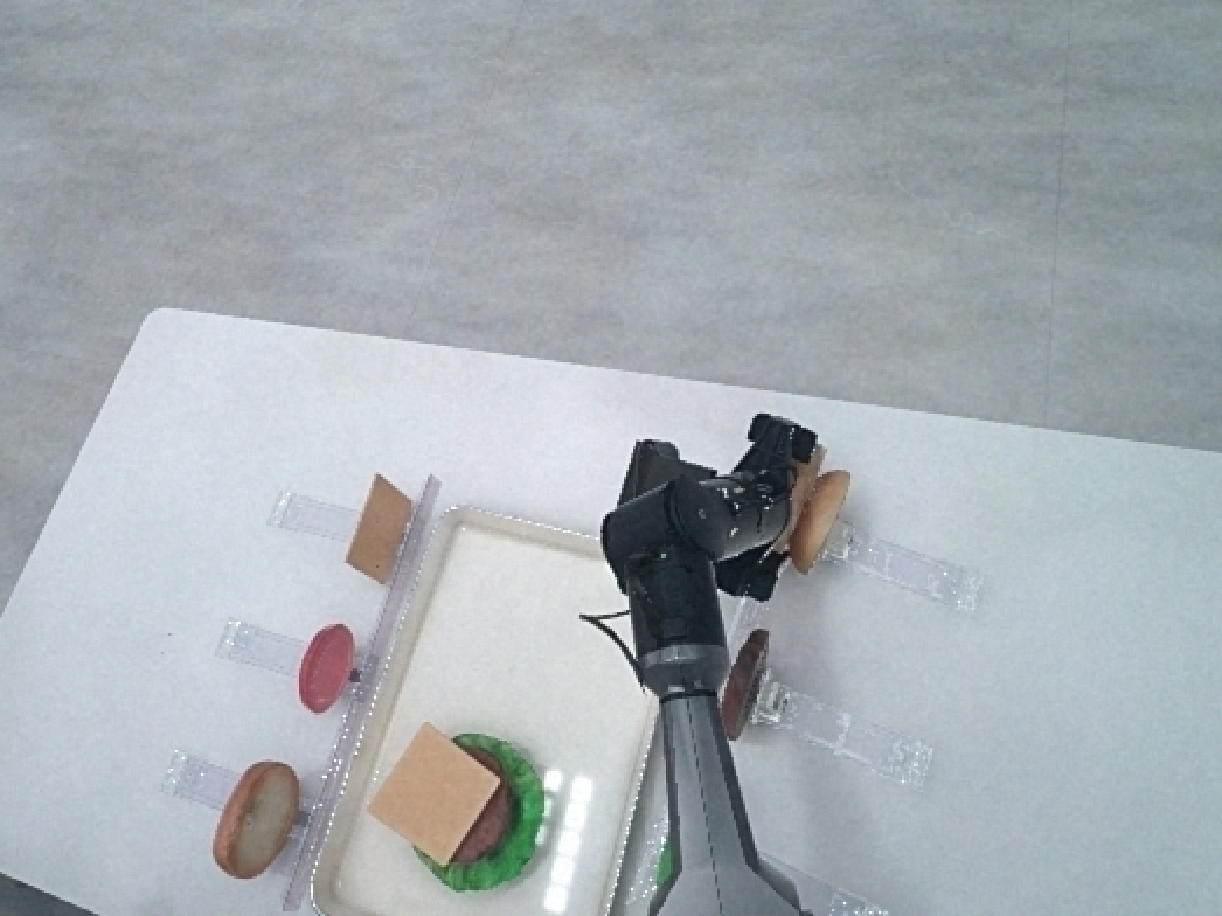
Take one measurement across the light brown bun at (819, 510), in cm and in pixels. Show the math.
Real span ≈ 8.6 cm
Edges: (794, 563), (840, 470)
Apparent span = √((840 - 794)² + (563 - 470)²) = 104 px
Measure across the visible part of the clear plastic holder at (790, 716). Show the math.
Real span ≈ 14.1 cm
Edges: (757, 694), (929, 767)
Apparent span = √((929 - 757)² + (767 - 694)²) = 187 px
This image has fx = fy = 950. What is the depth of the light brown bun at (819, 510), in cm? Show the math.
Distance from the camera = focal length · real span / apparent span = 950 · 8.6 / 104 = 78.6 cm
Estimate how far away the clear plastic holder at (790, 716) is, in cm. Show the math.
Distance from the camera = focal length · real span / apparent span = 950 · 14.1 / 187 = 71.6 cm
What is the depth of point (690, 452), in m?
0.913
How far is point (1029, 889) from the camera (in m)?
0.694
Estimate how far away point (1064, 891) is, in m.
0.688
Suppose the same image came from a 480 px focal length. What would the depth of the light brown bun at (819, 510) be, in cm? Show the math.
Distance from the camera = focal length · real span / apparent span = 480 · 8.6 / 104 = 39.7 cm
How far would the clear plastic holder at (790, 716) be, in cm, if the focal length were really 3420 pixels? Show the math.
Distance from the camera = focal length · real span / apparent span = 3420 · 14.1 / 187 = 257.9 cm
